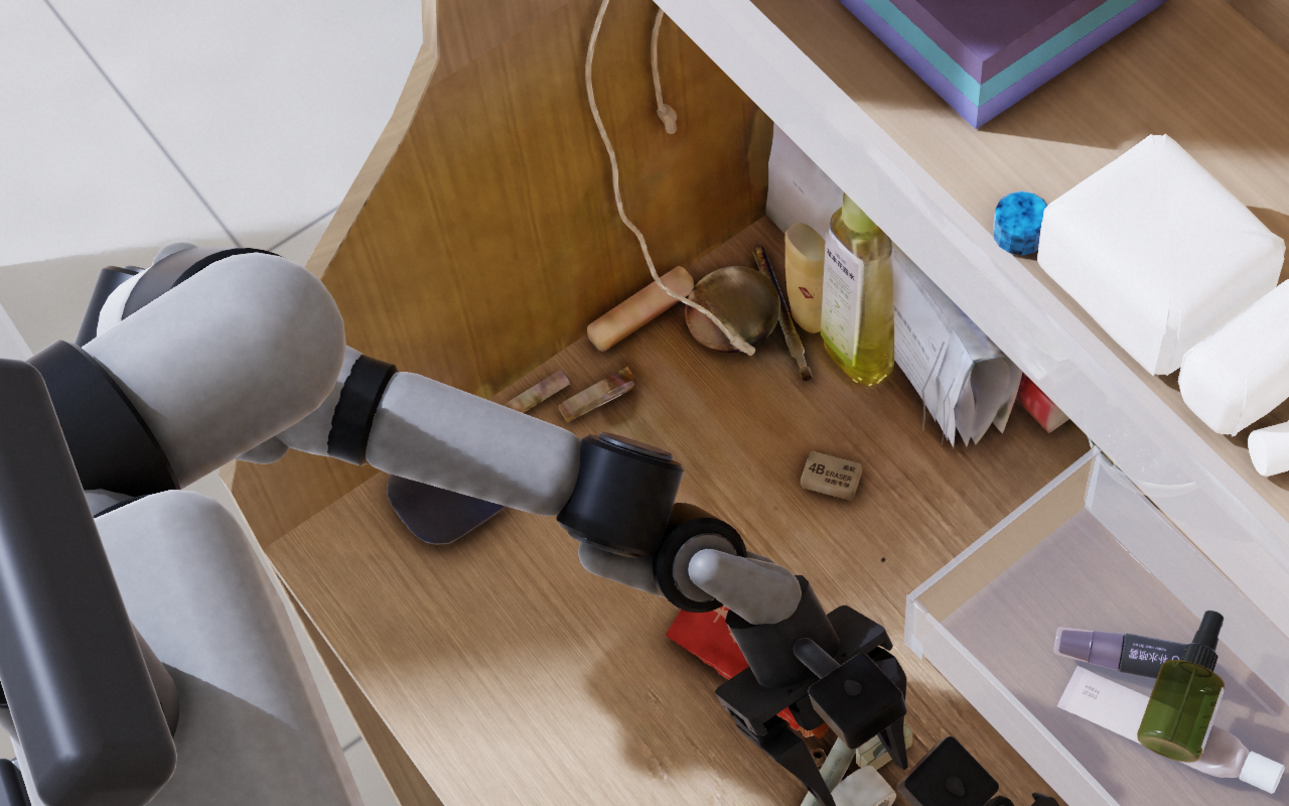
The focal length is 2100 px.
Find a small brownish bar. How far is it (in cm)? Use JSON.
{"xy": [623, 381], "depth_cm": 154.4}
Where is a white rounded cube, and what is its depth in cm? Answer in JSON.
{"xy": [1180, 278], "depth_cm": 105.6}
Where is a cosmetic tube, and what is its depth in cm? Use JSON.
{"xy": [1097, 704], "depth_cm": 139.9}
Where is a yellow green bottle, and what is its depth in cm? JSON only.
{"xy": [855, 278], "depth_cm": 141.9}
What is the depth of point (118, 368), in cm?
93.2
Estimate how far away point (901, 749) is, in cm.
131.7
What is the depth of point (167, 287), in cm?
97.5
